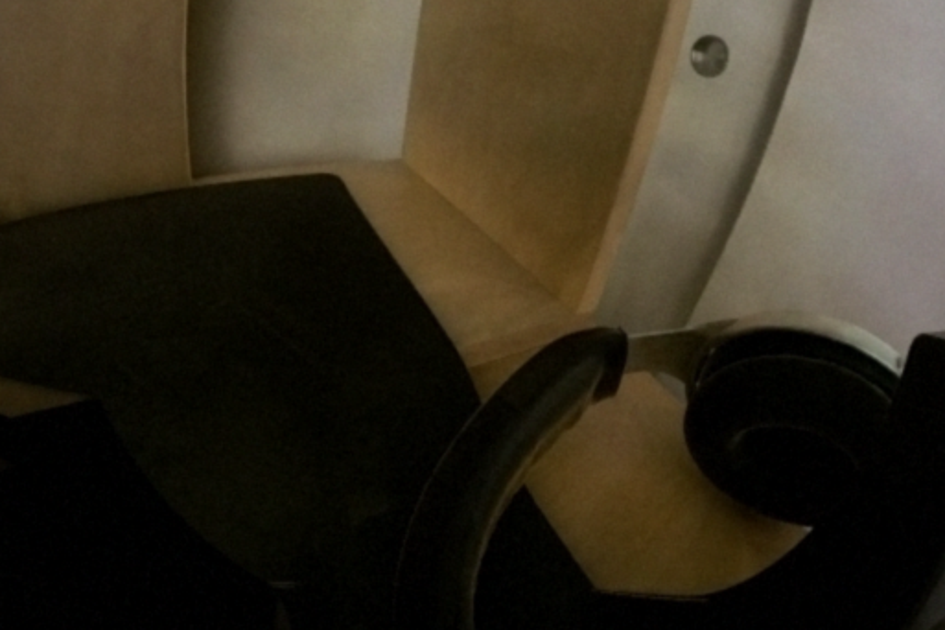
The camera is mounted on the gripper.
Lining the jaws up with the spot at (548, 19) requires a translation of 49 mm to the right and 222 mm up.
The off-center distance of the headphones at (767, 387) from the gripper centerline is 100 mm to the right.
The spot at (273, 564) lies ahead of the gripper tips, along the gripper axis, by 15 mm.
The off-center distance of the spot at (273, 564) from the gripper centerline is 59 mm to the left.
In the eye-in-hand camera, the up/down gap between the gripper's aim and the headphones is 54 mm up.
